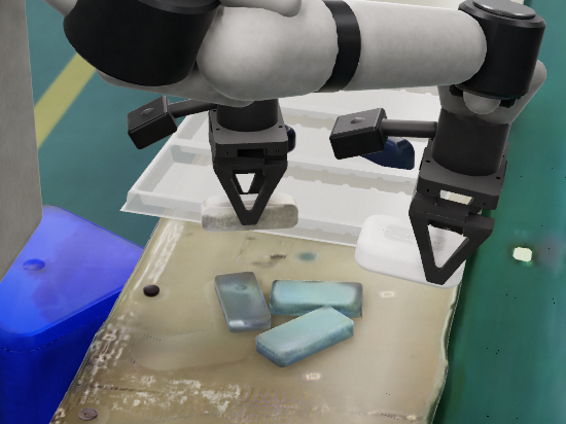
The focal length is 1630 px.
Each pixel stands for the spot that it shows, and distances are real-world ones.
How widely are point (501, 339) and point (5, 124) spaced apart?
19.41 inches

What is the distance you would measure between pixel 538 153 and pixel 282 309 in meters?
0.476

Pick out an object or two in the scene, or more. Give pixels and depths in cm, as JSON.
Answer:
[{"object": "pale blue sponge", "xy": [333, 323], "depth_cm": 147.2}]

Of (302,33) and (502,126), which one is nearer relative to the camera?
(302,33)

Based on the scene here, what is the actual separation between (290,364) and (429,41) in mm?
427

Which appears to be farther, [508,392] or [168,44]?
[508,392]

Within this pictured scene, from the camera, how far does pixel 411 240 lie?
1.355 meters

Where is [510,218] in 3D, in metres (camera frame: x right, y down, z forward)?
(0.239, 0.007, 1.717)

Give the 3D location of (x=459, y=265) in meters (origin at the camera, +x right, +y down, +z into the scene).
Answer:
(0.142, 0.043, 1.320)

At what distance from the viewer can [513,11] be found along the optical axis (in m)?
1.155

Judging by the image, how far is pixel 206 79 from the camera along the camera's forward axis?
1044 millimetres

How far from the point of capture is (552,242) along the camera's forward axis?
1.672m

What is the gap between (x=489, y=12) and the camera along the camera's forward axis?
1156mm

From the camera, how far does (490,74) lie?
3.795 feet

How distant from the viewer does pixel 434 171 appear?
1289 millimetres

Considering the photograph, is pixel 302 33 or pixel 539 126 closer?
pixel 302 33

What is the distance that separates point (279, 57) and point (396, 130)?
11.96 inches

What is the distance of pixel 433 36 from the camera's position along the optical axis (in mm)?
1109
